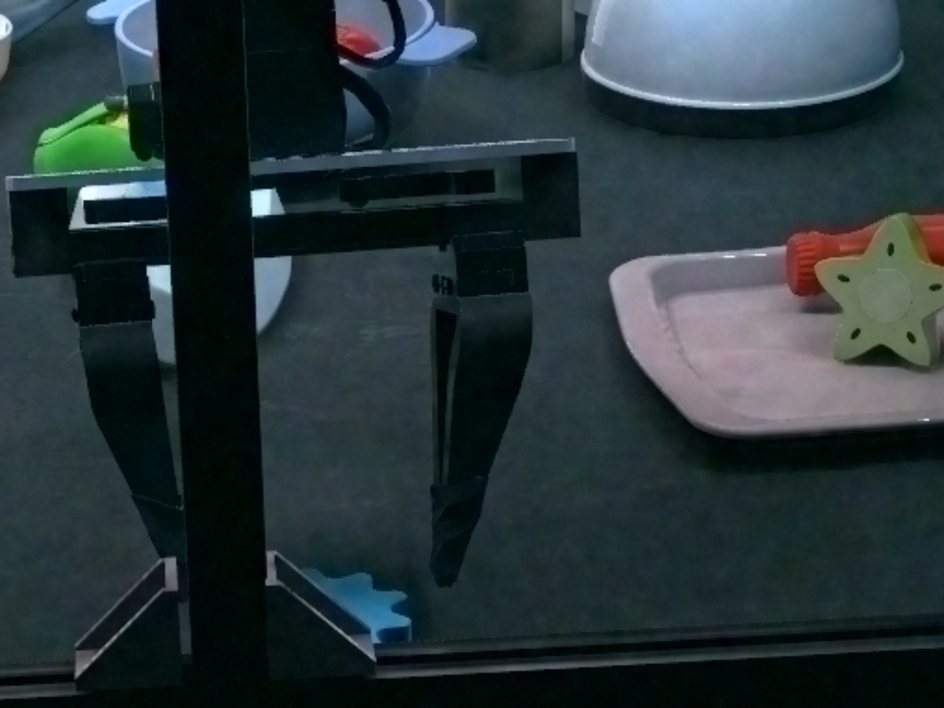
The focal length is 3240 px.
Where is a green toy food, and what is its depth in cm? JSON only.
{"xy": [887, 275], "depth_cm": 101.0}
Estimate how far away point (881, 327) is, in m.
1.014
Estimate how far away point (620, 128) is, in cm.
124.2
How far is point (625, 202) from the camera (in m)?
1.170
